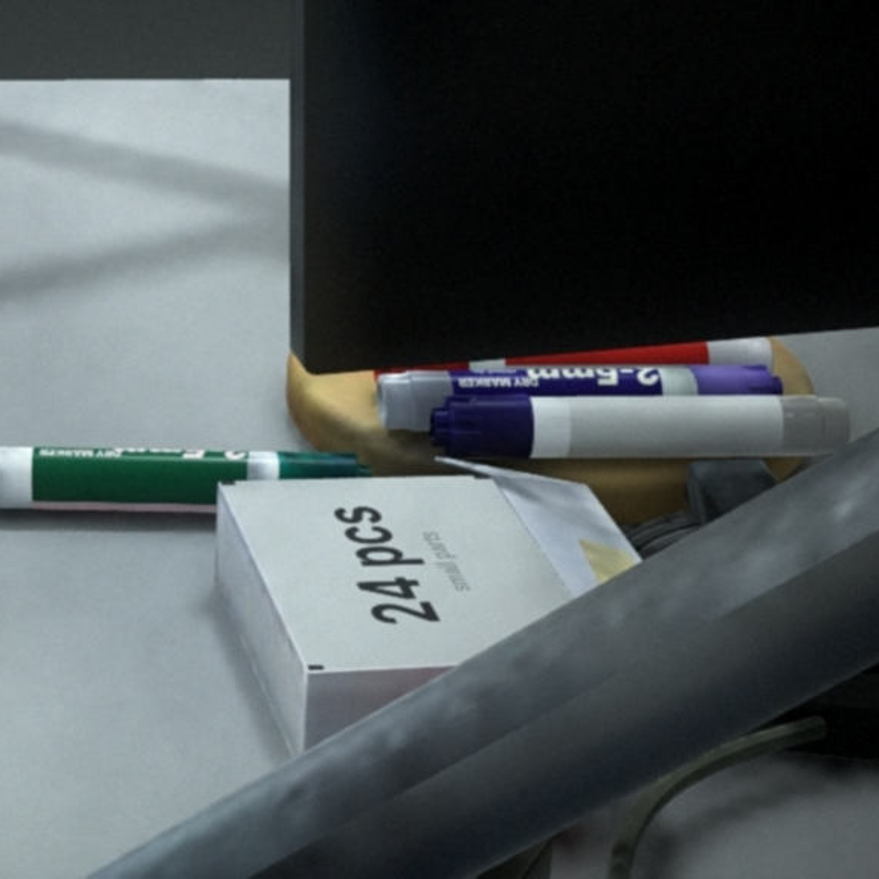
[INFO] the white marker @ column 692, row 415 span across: 2 cm
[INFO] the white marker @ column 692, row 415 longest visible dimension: 10 cm
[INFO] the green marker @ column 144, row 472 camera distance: 94 cm
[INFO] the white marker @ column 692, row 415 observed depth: 94 cm
